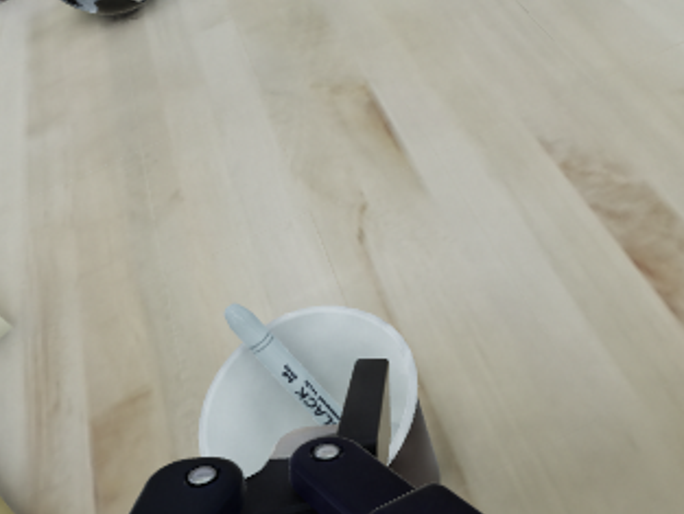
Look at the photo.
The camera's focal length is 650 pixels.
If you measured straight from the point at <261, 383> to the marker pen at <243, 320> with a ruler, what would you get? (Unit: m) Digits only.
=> 0.040
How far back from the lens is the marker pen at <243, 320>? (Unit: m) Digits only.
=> 0.272
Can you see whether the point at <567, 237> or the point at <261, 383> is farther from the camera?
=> point at <567, 237>
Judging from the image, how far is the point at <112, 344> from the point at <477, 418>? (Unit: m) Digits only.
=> 0.254
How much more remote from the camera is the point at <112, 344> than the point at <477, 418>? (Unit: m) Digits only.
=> 0.124
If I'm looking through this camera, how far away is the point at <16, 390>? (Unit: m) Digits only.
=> 0.468
